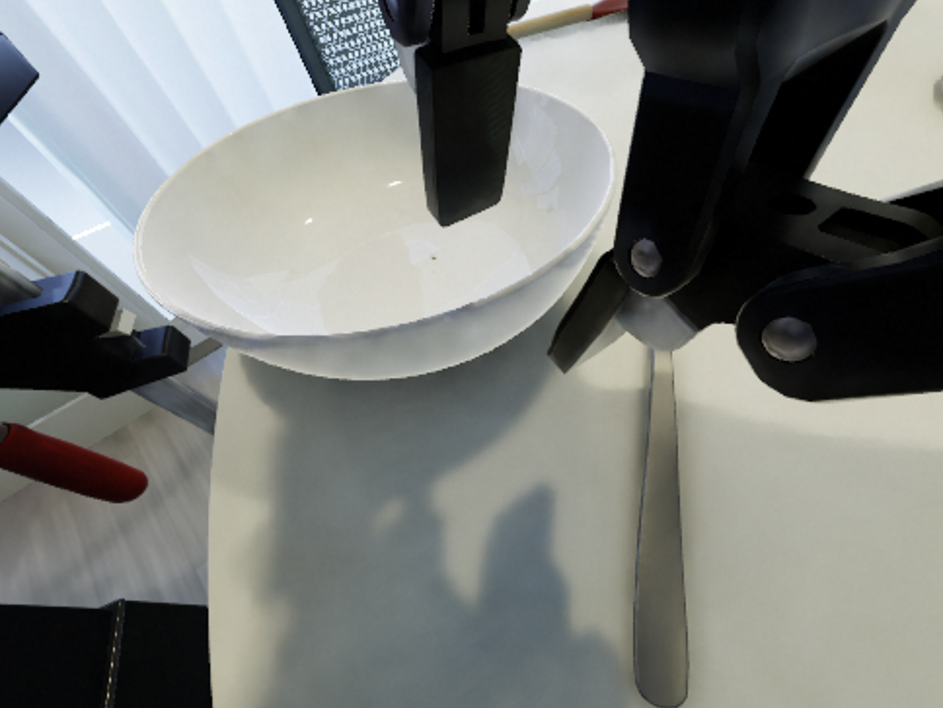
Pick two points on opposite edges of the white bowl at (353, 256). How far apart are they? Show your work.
True span ≈ 16.3 cm
Edges: (134, 230), (599, 230)
Apparent span = 599 − 134 = 465 px
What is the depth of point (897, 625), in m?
0.10
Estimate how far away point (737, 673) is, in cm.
9.6
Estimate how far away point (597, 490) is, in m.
0.12
